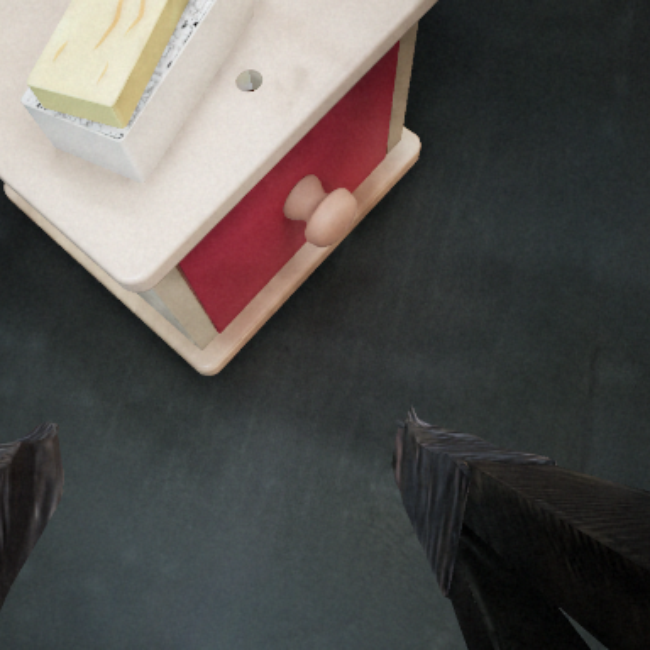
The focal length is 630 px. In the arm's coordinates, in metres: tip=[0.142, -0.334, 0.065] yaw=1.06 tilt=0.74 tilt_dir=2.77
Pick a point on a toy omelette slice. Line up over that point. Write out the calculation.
Toy omelette slice: at (93, 39)
Spot straight below the gripper: (290, 493)
Error right in the picture ≈ -0.039 m
Error up in the picture ≈ 0.104 m
Picture right, in the arm's axes = (cos(yaw), sin(yaw)) = (cos(1.06), sin(1.06)) = (0.489, 0.872)
Picture up, in the arm's axes = (-sin(yaw), cos(yaw)) = (-0.872, 0.489)
Move = error right × picture right + error up × picture up = -0.039 × (0.489, 0.872) + 0.104 × (-0.872, 0.489) = (-0.110, 0.017) m
Target = tip + move = (0.142, -0.334) + (-0.110, 0.017) = (0.032, -0.317) m
Length of the move = √((-0.110)² + 0.017²) = 0.111 m
Lined up before moving (within 0.02 m)? 0.111 ≥ 0.02, so no
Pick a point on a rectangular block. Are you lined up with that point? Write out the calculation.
Rectangular block: at (178, 63)
Spot straight below the gripper: (290, 493)
Error right in the picture ≈ -0.020 m
Error up in the picture ≈ 0.107 m
Picture right, in the arm's axes = (cos(yaw), sin(yaw)) = (cos(1.06), sin(1.06)) = (0.489, 0.872)
Picture up, in the arm's axes = (-sin(yaw), cos(yaw)) = (-0.872, 0.489)
Move = error right × picture right + error up × picture up = -0.020 × (0.489, 0.872) + 0.107 × (-0.872, 0.489) = (-0.103, 0.035) m
Target = tip + move = (0.142, -0.334) + (-0.103, 0.035) = (0.039, -0.299) m
Length of the move = √((-0.103)² + 0.035²) = 0.109 m
Lined up (within 0.02 m)? 0.109 ≥ 0.02, so no
